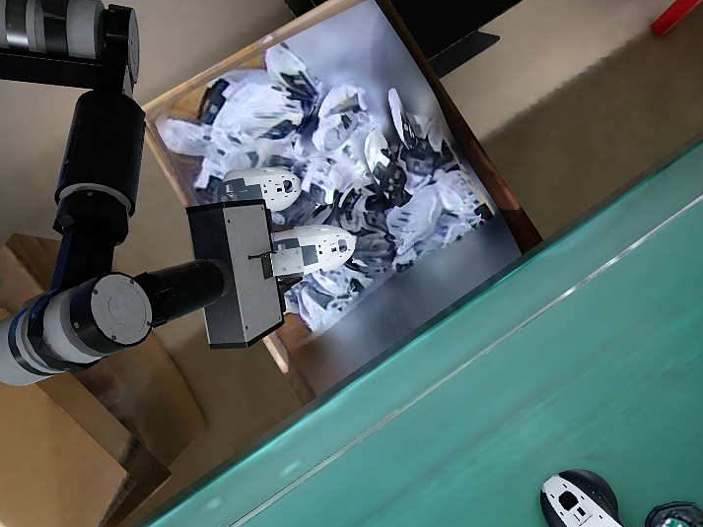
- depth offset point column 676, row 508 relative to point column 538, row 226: -774 mm
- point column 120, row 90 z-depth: 454 mm
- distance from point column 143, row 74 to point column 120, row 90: 953 mm
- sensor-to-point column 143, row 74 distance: 1276 mm
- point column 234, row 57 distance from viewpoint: 672 mm
